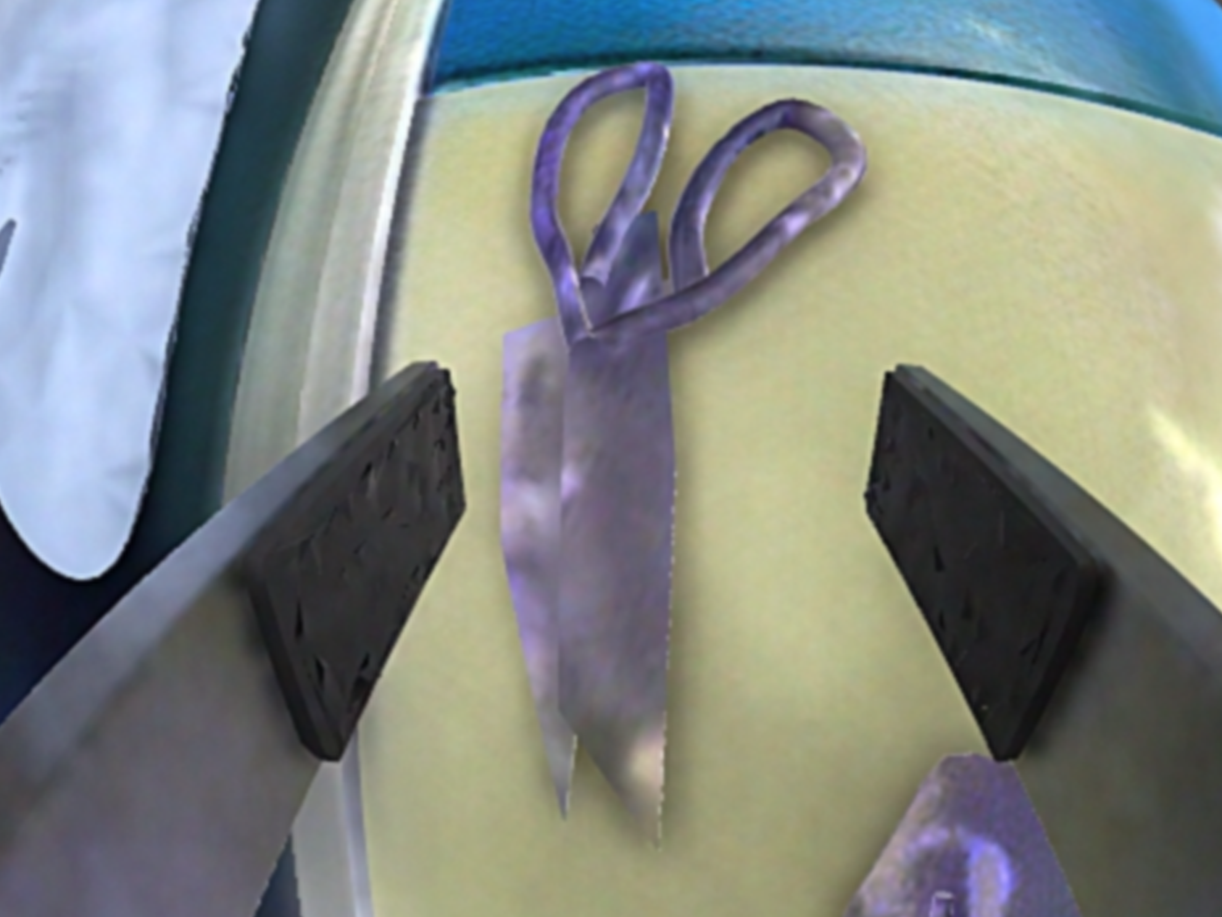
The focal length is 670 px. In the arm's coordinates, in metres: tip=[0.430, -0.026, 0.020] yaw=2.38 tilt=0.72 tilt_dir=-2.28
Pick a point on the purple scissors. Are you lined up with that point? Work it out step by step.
Purple scissors: pixel (578, 559)
Going straight down, the gripper lands at: (674, 527)
Gap right in the image: about -0.021 m
Gap up in the image: about -0.009 m
Image right, in the arm's axes = (cos(yaw), sin(yaw)) = (cos(2.38), sin(2.38)) = (-0.724, 0.690)
Image up, in the arm's axes = (-sin(yaw), cos(yaw)) = (-0.690, -0.724)
Move = gap right * image right + gap up * image up = -0.021 * (-0.724, 0.690) + (-0.009) * (-0.690, -0.724) = (0.021, -0.008) m
New position = tip + move = (0.430, -0.026) + (0.021, -0.008) = (0.451, -0.034) m
Length of the move = sqrt(0.021^2 + (-0.008)^2) = 0.022 m
Lined up (within 0.02 m)? 0.022 >= 0.02, so no
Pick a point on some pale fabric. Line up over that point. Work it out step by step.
Pale fabric: pixel (80, 164)
Going straight down, the gripper lands at: (674, 527)
Gap right in the image: about -0.242 m
Gap up in the image: about 0.145 m
Image right, in the arm's axes = (cos(yaw), sin(yaw)) = (cos(2.38), sin(2.38)) = (-0.724, 0.690)
Image up, in the arm's axes = (-sin(yaw), cos(yaw)) = (-0.690, -0.724)
Move = gap right * image right + gap up * image up = -0.242 * (-0.724, 0.690) + 0.145 * (-0.690, -0.724) = (0.075, -0.272) m
New position = tip + move = (0.430, -0.026) + (0.075, -0.272) = (0.505, -0.298) m
Length of the move = sqrt(0.075^2 + (-0.272)^2) = 0.282 m
Lined up before moving (within 0.02 m)? 0.282 >= 0.02, so no
